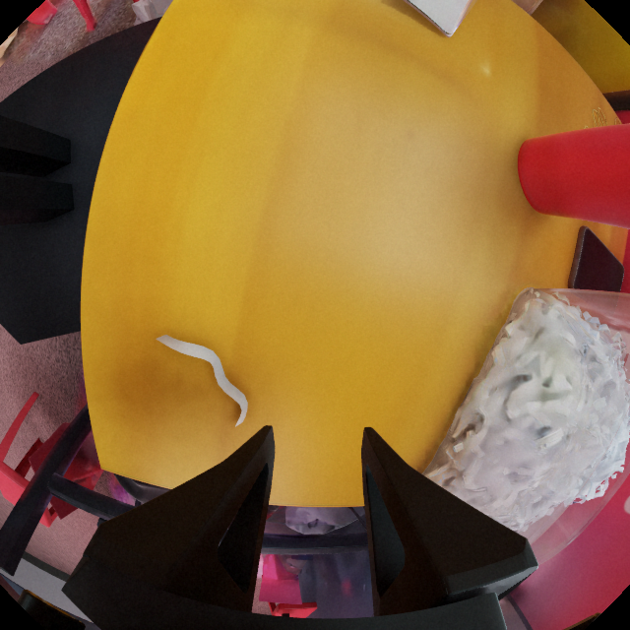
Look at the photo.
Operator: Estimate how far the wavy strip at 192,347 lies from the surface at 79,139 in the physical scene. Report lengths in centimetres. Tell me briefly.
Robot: About 52.3 centimetres, straight-line.
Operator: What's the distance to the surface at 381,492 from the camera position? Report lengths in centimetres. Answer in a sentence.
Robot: It's 6.7 centimetres away.
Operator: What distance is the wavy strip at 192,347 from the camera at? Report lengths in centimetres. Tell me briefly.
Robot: Estimated at 16.9 centimetres.
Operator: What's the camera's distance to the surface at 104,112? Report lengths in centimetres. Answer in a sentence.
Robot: It's 32.3 centimetres away.
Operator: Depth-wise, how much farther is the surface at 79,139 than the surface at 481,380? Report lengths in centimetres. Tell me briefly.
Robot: Estimated 11.5 centimetres.
